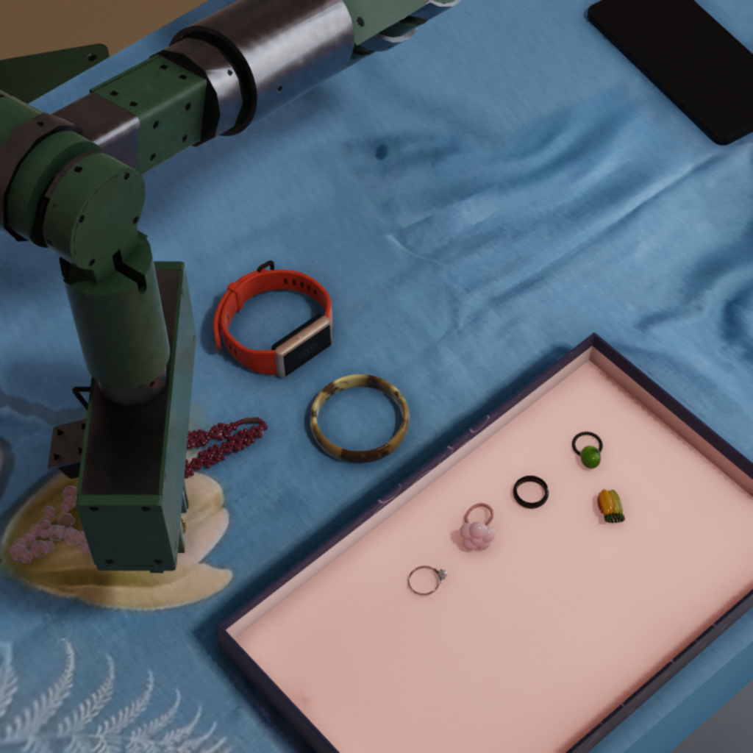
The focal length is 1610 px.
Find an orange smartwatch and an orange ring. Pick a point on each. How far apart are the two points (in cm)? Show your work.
Orange smartwatch: pixel (243, 289), depth ≈ 105.4 cm
Orange ring: pixel (612, 500), depth ≈ 96.7 cm
Gap across the image ≈ 26.4 cm
Depth gap = 105.4 − 96.7 = 8.7 cm
Total distance = √(gap across the image² + depth gap²) = √(26.4² + 8.7²) = 27.8 cm
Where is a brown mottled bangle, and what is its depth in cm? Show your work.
Pixel: (387, 388)
Opposite edges: (310, 418), (409, 418)
Size in the image = 409 − 310 = 99 px
Physical size ≈ 6.2 cm
Distance = focal length × physical size / size in the image = 1610 × 6.2 / 99 = 100.8 cm
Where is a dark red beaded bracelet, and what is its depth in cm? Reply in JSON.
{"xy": [240, 444], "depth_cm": 100.2}
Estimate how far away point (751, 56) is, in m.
1.184
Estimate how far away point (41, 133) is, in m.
0.719
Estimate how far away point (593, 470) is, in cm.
99.2
